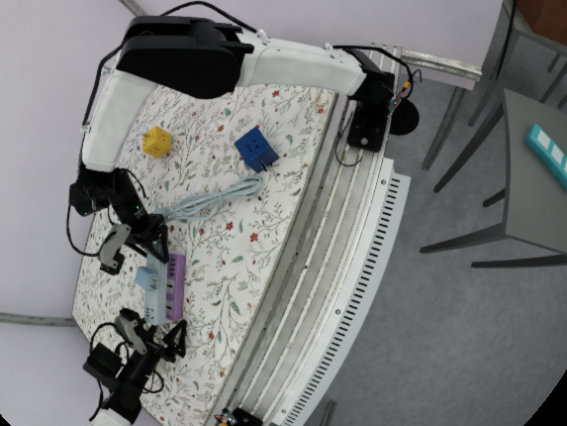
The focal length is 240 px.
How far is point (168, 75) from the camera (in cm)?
20.7
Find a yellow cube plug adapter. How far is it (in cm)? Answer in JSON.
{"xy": [154, 144], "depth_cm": 59.6}
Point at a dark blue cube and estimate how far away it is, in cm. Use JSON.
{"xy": [253, 157], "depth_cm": 45.9}
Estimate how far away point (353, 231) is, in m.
0.414
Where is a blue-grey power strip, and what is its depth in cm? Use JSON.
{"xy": [159, 309], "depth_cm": 41.0}
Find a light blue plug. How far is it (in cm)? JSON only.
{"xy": [142, 272], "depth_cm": 40.6}
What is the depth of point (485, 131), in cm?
46.0
